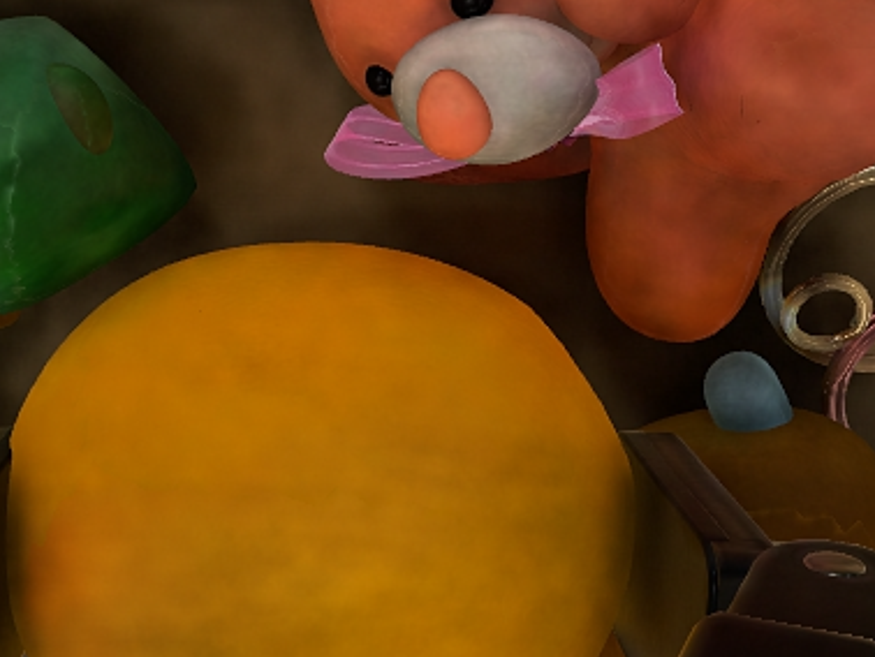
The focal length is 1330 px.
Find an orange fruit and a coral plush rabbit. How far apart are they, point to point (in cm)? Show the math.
Orange fruit: pixel (204, 445), depth ≈ 11.6 cm
Coral plush rabbit: pixel (730, 121), depth ≈ 11.3 cm
Gap in the image plane ≈ 5.3 cm
Depth gap = 11.6 - 11.3 = 0.3 cm
Straight-line distance = √(gap in the image plane² + depth gap²) = √(5.3² + 0.3²) = 5.3 cm
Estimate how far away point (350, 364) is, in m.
0.120
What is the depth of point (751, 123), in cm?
11.1
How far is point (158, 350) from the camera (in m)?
0.126
